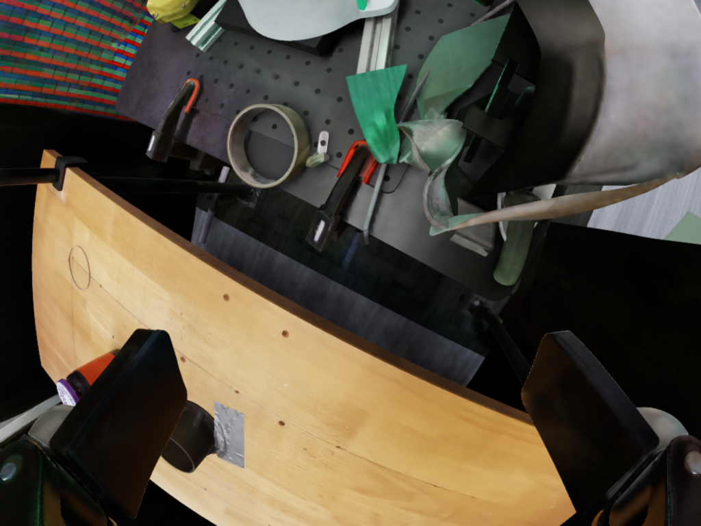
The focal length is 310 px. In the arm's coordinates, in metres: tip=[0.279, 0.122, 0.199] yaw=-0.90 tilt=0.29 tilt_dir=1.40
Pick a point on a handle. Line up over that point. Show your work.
Handle: at (513, 258)
Spot straight below the gripper: (397, 239)
Offset right in the picture ≈ 0.107 m
Offset up in the picture ≈ -0.011 m
Picture right, in the arm's axes = (cos(yaw), sin(yaw)) = (cos(-0.90), sin(-0.90)) = (0.622, -0.783)
Picture up, in the arm's axes = (-sin(yaw), cos(yaw)) = (0.783, 0.622)
Move = offset right × picture right + offset up × picture up = 0.107 × (0.622, -0.783) + (-0.011) × (0.783, 0.622) = (0.058, -0.091) m
New position = tip + move = (0.279, 0.122) + (0.058, -0.091) = (0.337, 0.031) m
Length of the move = √(0.058² + (-0.091)²) = 0.108 m
Lined up before moving (within 0.02 m)? 0.108 ≥ 0.02, so no
